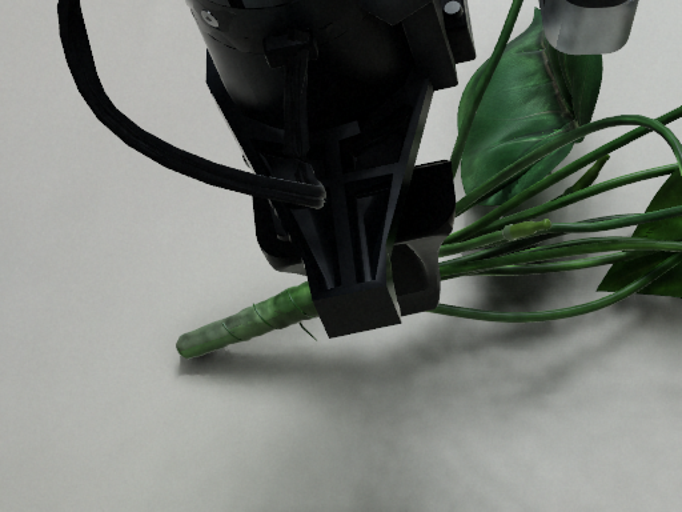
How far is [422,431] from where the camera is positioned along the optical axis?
735 mm

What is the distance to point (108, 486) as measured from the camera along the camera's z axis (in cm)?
74.8

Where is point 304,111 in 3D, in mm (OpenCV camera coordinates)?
(-9, -37, 591)

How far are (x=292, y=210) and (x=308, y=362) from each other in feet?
0.489

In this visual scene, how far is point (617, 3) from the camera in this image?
58.3cm

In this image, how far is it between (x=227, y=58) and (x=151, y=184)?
20.9 cm

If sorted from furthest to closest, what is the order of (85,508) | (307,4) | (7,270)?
(7,270) > (85,508) > (307,4)

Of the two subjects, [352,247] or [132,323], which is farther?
[132,323]

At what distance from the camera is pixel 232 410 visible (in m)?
0.754

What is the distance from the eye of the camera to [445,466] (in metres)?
0.726

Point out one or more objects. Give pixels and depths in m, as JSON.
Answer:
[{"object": "artificial anthurium plant", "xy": [501, 102], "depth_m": 0.776}]

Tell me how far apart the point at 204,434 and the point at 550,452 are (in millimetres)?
113

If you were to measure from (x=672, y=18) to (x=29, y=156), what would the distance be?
0.761 ft

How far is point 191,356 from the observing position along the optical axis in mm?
763

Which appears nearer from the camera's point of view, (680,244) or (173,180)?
(680,244)

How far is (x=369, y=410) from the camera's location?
74.3 cm

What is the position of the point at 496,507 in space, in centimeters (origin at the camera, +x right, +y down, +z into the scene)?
(4.8, 7.7, 71.4)

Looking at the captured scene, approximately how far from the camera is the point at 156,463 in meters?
0.749
